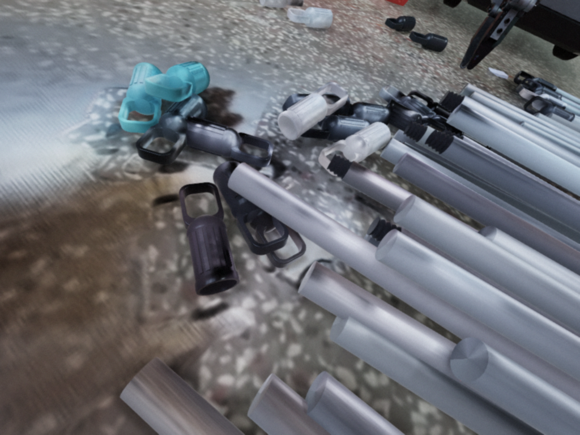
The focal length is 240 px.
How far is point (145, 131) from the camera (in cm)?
20.3
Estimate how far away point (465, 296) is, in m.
0.128
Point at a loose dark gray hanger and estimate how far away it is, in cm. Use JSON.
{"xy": [174, 129], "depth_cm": 20.3}
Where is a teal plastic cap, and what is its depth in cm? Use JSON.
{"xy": [177, 81], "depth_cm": 21.4}
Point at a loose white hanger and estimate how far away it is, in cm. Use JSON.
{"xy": [364, 143], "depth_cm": 23.0}
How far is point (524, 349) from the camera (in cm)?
14.9
